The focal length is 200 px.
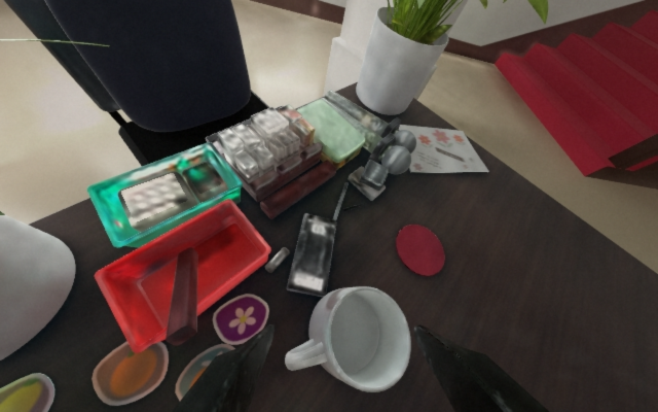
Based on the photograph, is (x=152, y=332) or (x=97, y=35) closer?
(x=152, y=332)

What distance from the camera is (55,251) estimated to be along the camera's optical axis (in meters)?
0.22

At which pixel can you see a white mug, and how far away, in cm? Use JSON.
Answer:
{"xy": [374, 324], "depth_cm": 26.8}

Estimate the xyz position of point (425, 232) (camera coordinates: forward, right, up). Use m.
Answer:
(0.359, 0.173, -0.047)

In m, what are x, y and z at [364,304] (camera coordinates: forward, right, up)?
(0.277, 0.049, -0.136)

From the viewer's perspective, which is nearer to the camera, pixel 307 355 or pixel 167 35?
pixel 307 355

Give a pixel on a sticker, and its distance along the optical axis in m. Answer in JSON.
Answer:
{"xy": [134, 379], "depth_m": 0.205}

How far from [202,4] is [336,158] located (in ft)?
1.72

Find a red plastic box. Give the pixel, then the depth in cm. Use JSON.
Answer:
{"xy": [145, 293], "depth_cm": 23.9}

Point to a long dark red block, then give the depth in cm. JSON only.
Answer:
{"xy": [302, 183], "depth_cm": 33.2}

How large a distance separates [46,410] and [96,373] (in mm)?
37

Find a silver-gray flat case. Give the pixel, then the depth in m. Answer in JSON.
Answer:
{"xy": [315, 230], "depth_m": 0.303}

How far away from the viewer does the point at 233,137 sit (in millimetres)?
286

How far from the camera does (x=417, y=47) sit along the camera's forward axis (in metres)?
0.37

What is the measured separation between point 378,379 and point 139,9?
0.77 metres

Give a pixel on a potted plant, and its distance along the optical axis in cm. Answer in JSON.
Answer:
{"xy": [387, 82], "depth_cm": 43.7}

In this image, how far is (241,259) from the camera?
0.28 metres

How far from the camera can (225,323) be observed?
0.24m

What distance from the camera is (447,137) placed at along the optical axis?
508 millimetres

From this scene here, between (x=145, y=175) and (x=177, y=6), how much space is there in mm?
465

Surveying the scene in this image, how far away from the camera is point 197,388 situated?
2.39 inches

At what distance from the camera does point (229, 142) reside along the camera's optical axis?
0.921 ft

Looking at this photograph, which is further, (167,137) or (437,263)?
(167,137)
